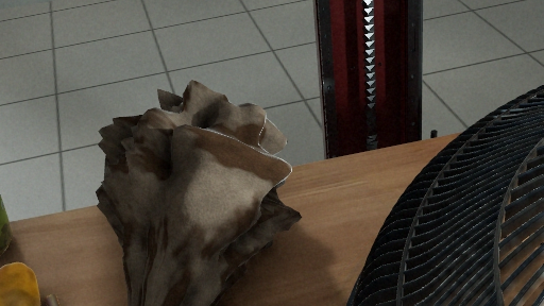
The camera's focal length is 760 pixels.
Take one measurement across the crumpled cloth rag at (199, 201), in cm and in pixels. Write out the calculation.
Real size ≈ 12.9 cm
Edges: (169, 92), (225, 292)
Size in pixels = √((225 − 169)² + (292 − 92)²) = 208 px
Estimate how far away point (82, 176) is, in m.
2.014
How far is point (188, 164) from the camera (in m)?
0.428
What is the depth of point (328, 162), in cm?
57.8
